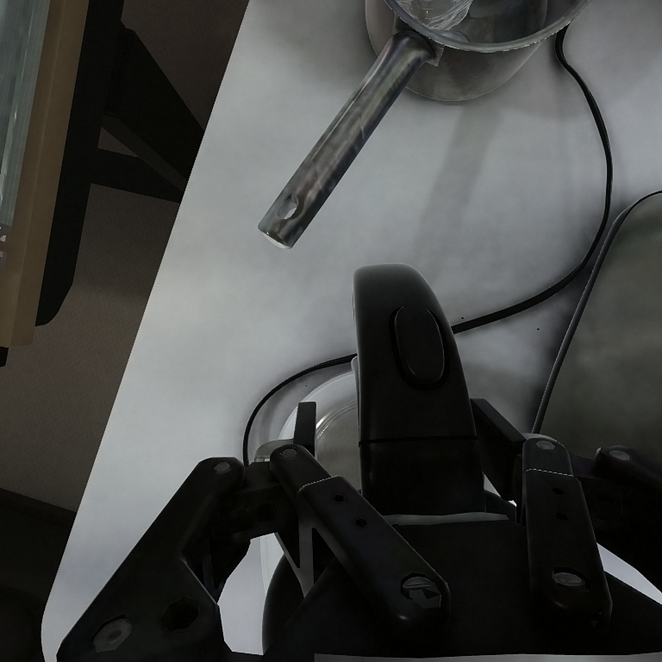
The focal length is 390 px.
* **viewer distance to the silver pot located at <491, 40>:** 302 mm
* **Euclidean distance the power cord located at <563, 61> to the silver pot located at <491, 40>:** 56 mm
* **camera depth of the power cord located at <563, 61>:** 298 mm
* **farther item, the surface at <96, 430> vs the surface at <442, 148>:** the surface at <96, 430>
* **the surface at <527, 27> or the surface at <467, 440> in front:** the surface at <467, 440>
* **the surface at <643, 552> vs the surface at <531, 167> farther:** the surface at <531, 167>
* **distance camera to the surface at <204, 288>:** 314 mm
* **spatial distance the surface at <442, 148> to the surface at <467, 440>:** 259 mm
